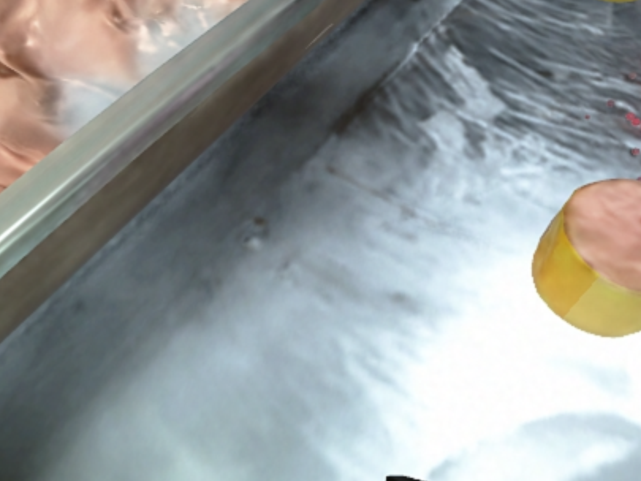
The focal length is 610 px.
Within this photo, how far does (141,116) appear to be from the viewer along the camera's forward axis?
0.127 metres

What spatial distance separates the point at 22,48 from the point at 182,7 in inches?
2.60

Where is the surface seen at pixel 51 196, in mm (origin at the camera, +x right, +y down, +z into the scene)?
(-52, -8, 114)

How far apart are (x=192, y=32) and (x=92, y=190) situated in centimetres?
14.1

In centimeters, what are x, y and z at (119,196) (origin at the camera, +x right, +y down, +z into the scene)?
(-5.5, -1.2, 16.5)

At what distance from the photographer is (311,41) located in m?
0.225

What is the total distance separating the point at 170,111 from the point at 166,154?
0.151 feet

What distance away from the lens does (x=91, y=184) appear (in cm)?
11.9

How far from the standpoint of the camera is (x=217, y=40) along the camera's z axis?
14.1 cm

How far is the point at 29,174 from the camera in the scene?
0.382ft

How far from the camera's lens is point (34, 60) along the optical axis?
0.224 m

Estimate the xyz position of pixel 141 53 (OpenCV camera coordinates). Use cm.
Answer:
(-6.9, -7.3, 22.9)

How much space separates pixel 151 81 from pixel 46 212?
0.126ft

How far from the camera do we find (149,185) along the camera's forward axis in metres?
0.180

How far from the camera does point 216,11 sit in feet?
0.814

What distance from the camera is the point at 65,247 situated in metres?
0.156
